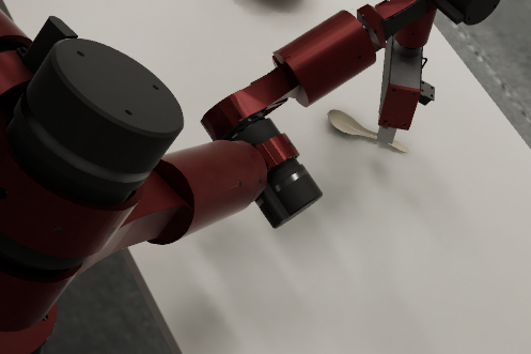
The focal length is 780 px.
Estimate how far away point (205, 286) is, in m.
0.932
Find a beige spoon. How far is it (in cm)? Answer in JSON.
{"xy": [345, 119], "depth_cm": 117.7}
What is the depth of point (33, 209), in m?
0.423
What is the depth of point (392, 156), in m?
1.180
